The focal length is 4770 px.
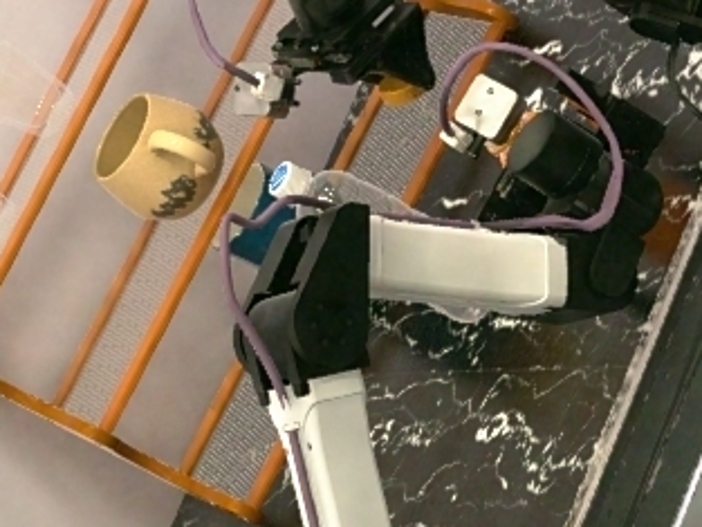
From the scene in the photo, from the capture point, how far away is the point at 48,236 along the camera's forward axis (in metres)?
4.221

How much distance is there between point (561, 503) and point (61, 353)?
0.710 meters

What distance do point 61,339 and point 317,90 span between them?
343mm

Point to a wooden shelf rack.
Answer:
(153, 265)

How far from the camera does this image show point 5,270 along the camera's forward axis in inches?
159.61

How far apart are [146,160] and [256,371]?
62.9cm

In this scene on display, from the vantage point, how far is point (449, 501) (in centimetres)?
382.0

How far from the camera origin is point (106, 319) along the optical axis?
4.186 metres

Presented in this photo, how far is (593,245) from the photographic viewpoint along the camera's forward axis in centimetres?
357.5

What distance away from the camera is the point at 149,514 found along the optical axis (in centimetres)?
425.5

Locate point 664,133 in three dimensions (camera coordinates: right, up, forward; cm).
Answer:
(24.7, 10.2, 374.3)

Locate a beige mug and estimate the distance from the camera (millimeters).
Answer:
(164,151), 4072 millimeters

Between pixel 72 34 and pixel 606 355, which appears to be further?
pixel 72 34

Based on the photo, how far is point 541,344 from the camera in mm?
3813

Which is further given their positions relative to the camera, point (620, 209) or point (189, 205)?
point (189, 205)

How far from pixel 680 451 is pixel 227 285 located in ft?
1.220

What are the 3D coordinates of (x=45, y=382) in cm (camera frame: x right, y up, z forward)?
(-26.9, -10.5, 421.4)

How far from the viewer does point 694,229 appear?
145.68 inches
